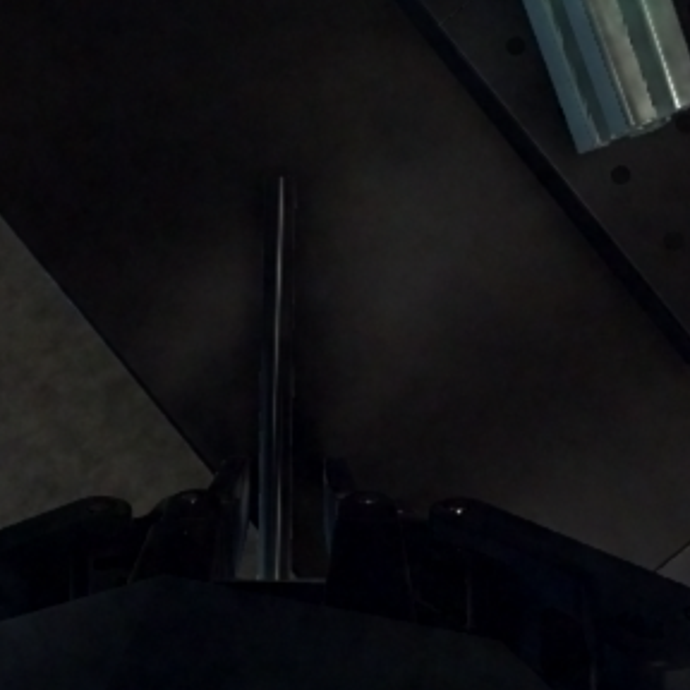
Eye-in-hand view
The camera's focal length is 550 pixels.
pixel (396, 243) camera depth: 6.9 inches
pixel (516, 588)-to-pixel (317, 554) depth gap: 2.7 inches
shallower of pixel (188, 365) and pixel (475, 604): pixel (475, 604)
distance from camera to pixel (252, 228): 6.8 inches
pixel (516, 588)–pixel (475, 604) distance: 0.3 inches
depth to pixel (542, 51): 6.2 inches
